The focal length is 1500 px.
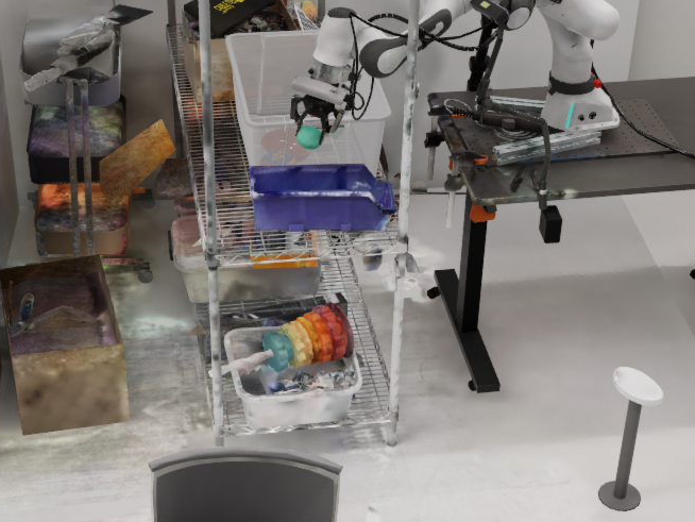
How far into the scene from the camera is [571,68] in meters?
4.143

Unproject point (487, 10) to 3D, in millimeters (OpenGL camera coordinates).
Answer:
(342, 614, -3664)

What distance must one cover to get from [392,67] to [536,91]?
38.16 inches

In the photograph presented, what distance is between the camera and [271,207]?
3.876m

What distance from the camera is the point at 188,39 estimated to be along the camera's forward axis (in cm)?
439.1

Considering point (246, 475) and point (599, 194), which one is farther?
point (599, 194)

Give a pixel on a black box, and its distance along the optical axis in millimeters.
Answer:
[226, 2], 4455 millimeters

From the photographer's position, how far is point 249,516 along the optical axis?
10.191 feet

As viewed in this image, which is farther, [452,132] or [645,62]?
[645,62]

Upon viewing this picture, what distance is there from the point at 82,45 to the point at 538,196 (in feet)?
4.955

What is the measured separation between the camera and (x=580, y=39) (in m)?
4.156

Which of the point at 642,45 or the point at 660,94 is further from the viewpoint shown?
the point at 642,45

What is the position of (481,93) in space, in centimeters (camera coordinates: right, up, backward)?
(34.2, 42.8, -381.2)

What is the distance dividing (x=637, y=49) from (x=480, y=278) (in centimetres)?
126.3

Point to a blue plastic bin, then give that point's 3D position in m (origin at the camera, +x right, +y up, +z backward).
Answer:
[338, 208], at (-0.023, 0.135, -3.894)

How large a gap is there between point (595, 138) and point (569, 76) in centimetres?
21.7

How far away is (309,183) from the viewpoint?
3.981m

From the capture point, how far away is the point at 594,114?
423.3 cm

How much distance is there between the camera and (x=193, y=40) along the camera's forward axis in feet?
14.367
